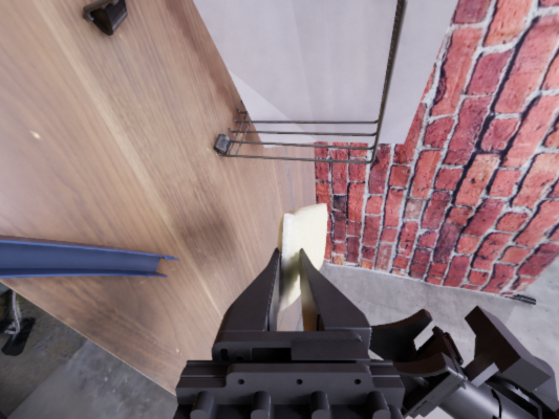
The distance from the dark wire file holder at (402, 6) to pixel (14, 14) is 22.2 centimeters.
From where the picture was taken, the dark wire file holder at (402, 6) is about 10.7 centimeters away.
From the lens, pixel (14, 14) is about 12.8 centimeters away.
The z-distance from the camera to pixel (93, 205) is 17.6 centimeters.
